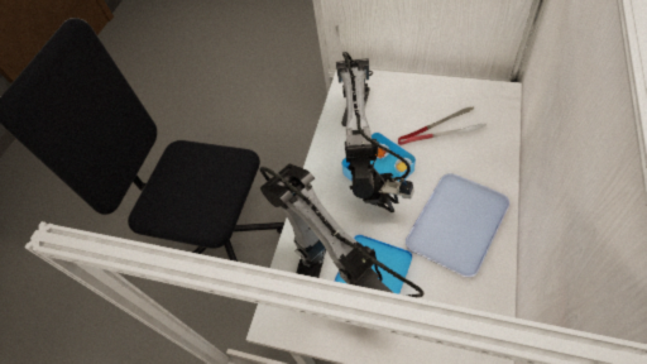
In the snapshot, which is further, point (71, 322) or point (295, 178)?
point (71, 322)

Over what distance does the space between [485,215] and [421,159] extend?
283mm

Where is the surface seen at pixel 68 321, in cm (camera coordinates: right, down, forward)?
(-122.1, 67.0, 213.8)

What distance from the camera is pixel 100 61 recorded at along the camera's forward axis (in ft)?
5.22

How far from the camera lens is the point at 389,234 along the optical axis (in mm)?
1375

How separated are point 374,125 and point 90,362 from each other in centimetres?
165.4

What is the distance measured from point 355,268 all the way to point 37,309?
6.409 feet

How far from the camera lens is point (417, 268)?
1.30 metres

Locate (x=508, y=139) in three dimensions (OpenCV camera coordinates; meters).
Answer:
(0.629, -0.144, 1.516)

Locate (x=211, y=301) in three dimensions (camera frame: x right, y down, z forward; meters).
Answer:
(-0.529, 0.564, 2.108)

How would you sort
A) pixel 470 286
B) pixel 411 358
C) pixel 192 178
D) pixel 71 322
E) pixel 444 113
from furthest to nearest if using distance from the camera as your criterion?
pixel 71 322 → pixel 192 178 → pixel 444 113 → pixel 470 286 → pixel 411 358

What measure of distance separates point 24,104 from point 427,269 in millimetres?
1289

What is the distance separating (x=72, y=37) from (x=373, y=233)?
1.17m

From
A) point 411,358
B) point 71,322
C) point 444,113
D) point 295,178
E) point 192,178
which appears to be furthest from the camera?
point 71,322

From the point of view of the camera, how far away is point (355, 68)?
1.21 m

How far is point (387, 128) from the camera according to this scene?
1607 millimetres

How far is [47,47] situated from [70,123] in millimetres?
247

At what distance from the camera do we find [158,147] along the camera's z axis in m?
2.69

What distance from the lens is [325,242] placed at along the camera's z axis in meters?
1.00

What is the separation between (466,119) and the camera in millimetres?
1585

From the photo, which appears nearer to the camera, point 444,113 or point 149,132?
point 444,113

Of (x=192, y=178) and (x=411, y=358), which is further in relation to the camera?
(x=192, y=178)

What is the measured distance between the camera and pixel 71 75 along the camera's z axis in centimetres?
147.6
